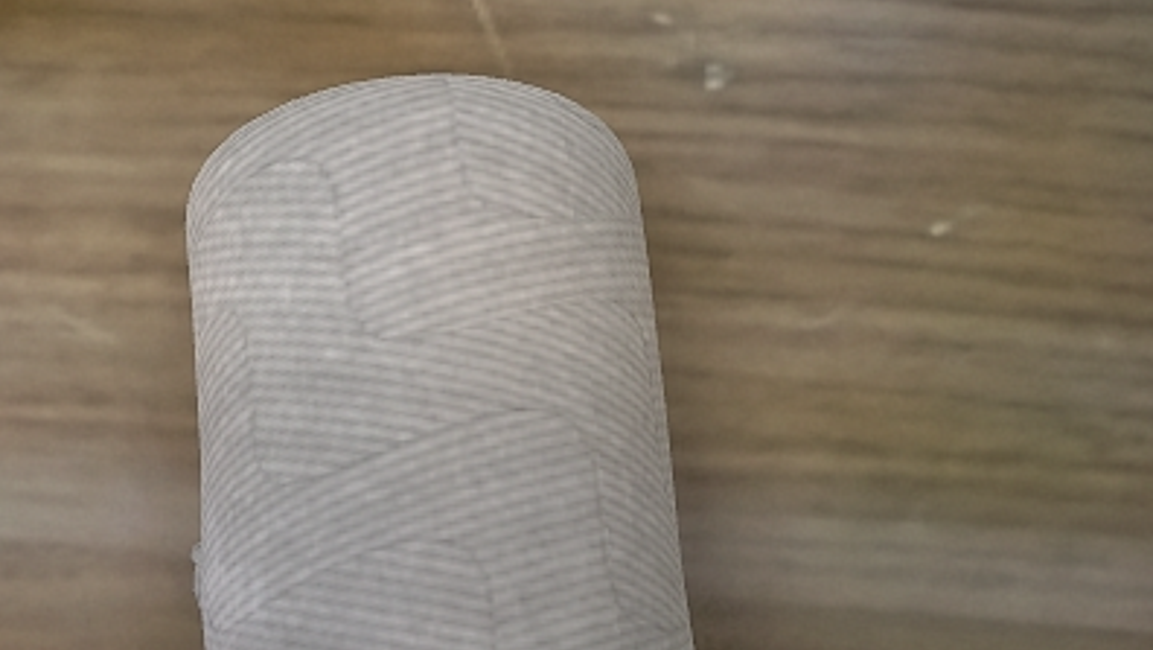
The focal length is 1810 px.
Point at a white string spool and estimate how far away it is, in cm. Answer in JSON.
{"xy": [490, 231], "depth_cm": 17.4}
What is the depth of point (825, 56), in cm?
23.2
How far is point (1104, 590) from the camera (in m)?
0.214
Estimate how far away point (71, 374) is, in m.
0.222
